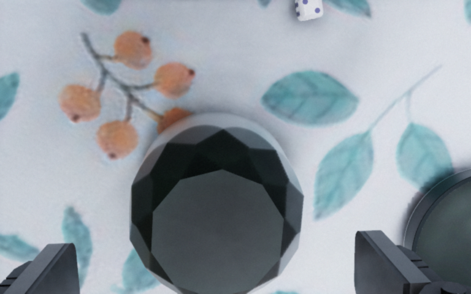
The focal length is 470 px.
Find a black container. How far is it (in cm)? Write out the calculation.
Position in the image: (216, 203)
Opposite edges: (129, 202), (303, 202)
Apparent size = 303 − 129 = 174 px
Actual size ≈ 6.7 cm
Depth = focal length × actual size / apparent size = 470 × 6.7 / 174 = 18.1 cm
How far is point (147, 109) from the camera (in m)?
0.228
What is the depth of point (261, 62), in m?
0.226
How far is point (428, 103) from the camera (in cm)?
23.5
